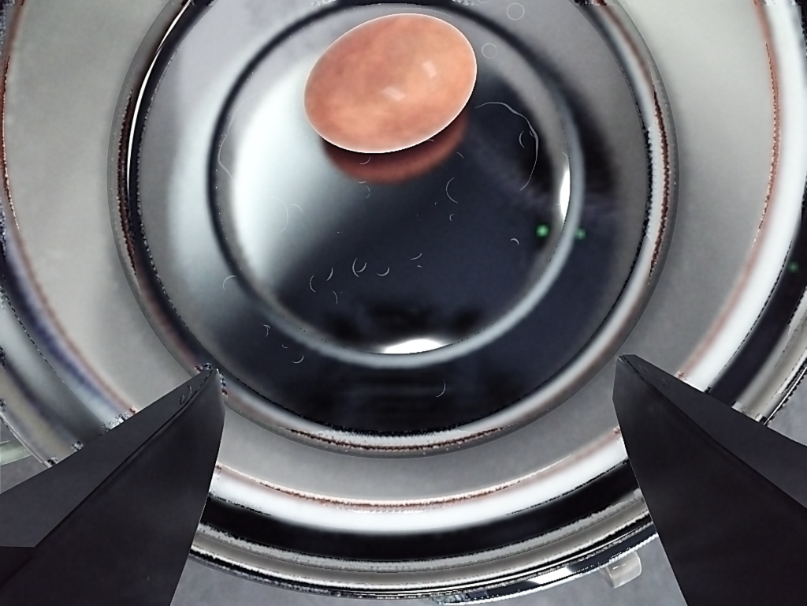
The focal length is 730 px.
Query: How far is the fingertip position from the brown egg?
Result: 119 mm
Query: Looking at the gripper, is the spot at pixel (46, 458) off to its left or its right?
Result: Left
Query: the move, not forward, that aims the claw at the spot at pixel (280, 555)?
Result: 32 mm left / 55 mm down
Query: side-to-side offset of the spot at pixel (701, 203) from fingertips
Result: 92 mm right
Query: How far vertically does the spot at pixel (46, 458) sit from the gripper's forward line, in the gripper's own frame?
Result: 30 mm down
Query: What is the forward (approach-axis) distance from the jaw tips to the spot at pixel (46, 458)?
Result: 21 mm
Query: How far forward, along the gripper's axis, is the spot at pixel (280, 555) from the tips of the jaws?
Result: 16 mm
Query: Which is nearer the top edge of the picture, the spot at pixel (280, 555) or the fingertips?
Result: The fingertips
